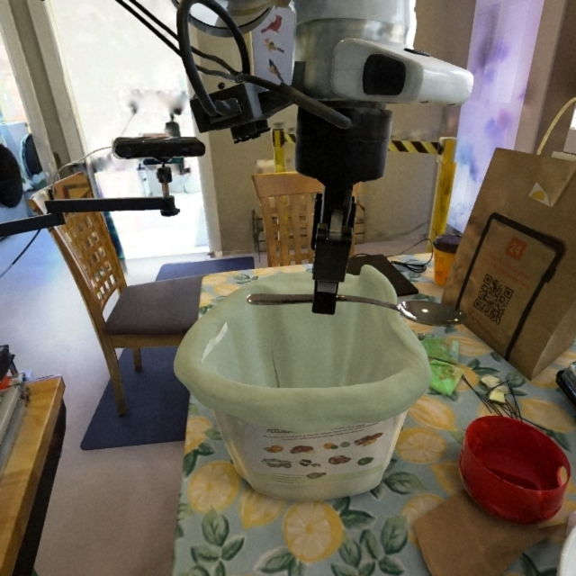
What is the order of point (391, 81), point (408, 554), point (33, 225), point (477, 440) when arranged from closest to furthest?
point (391, 81), point (408, 554), point (477, 440), point (33, 225)

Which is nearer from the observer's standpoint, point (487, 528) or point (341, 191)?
point (341, 191)

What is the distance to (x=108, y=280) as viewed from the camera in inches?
64.90

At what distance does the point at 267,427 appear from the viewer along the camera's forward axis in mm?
457

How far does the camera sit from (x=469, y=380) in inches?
28.86

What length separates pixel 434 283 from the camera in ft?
3.561

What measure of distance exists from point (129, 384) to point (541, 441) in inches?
69.17

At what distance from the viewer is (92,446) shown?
1.570 metres

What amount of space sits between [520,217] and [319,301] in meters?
0.568

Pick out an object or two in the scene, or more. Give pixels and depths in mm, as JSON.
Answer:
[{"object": "brown paper", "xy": [446, 547], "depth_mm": 469}, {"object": "spoon", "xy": [458, 317], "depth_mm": 382}, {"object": "chair", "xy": [276, 182], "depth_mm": 1515}, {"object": "red cup", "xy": [506, 446], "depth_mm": 572}]

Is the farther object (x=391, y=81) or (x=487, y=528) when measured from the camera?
(x=487, y=528)

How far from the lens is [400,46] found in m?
0.269

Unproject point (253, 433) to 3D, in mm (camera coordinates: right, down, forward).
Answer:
(-40, 170, 468)

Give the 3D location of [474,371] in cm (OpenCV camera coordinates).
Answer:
(35.2, 15.7, 75.5)

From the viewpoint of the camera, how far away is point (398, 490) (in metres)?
0.544

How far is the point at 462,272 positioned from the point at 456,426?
14.82 inches

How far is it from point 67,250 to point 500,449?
1.338 meters

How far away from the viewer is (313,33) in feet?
0.886
